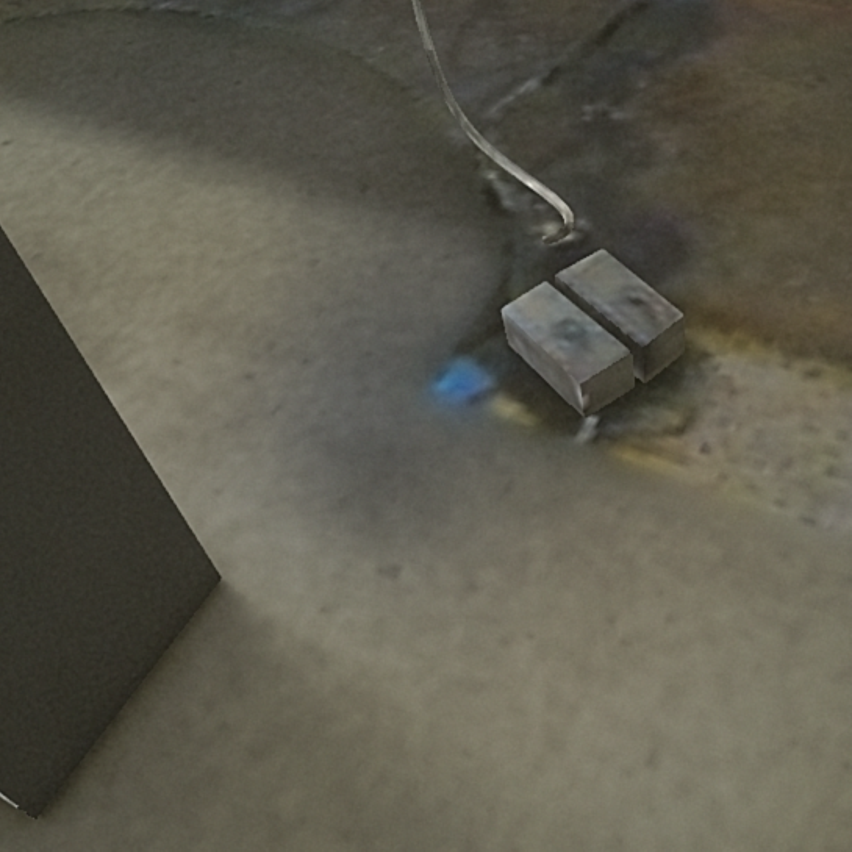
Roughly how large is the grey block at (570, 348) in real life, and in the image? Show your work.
Real size ≈ 8.2 cm
Opposite edges: (519, 297), (618, 396)
Size in pixels = √((618 - 519)² + (396 - 297)²) = 140 px
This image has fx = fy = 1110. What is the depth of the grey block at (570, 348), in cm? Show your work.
Depth = focal length · real size / size in pixels = 1110 · 8.2 / 140 = 65.0 cm
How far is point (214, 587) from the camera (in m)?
0.575
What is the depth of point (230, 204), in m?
0.780
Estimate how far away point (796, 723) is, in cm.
49.1
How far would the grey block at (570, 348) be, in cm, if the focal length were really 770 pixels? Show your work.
Depth = focal length · real size / size in pixels = 770 · 8.2 / 140 = 45.1 cm
